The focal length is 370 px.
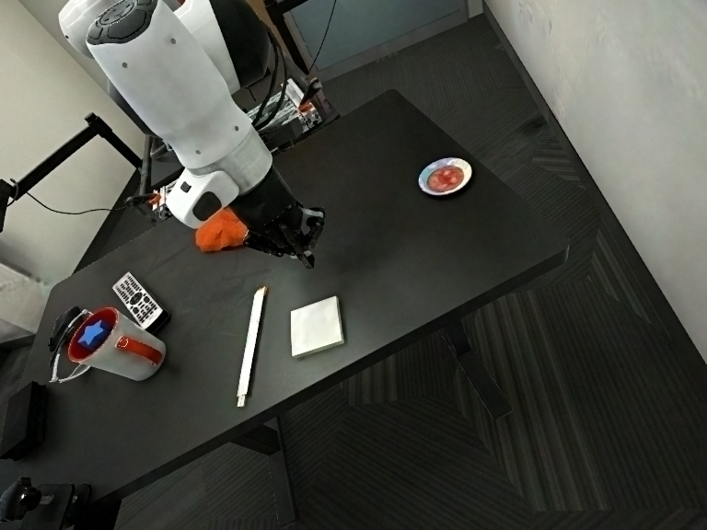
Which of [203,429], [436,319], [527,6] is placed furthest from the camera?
[527,6]

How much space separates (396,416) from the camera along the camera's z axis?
1.254 metres

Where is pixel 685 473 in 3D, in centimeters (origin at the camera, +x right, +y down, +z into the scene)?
(81.5, 51.2, 90.3)

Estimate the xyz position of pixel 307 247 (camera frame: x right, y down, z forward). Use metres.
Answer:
(-0.067, -0.024, 0.527)

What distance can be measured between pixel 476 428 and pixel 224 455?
37.48 inches

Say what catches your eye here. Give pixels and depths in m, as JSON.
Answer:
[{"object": "black table clamp", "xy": [50, 502], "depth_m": 0.493}, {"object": "clear safety glasses", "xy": [67, 334], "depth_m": 0.688}, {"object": "white remote control", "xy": [145, 311], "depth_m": 0.696}, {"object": "black rectangular block", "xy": [29, 405], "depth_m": 0.651}]

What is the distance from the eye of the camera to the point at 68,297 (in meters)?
0.877

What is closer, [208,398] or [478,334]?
[208,398]

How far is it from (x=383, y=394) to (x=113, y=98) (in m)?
1.187

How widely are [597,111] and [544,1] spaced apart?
0.582 meters

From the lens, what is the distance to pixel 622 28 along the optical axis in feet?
3.065

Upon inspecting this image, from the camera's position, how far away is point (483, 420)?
114.2 cm

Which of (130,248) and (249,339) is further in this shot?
(130,248)

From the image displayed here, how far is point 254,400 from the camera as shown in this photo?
0.518 meters

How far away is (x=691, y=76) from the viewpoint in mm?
730

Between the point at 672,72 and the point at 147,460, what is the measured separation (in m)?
1.223

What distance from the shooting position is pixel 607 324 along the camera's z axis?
1167 mm

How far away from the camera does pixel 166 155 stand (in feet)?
3.682
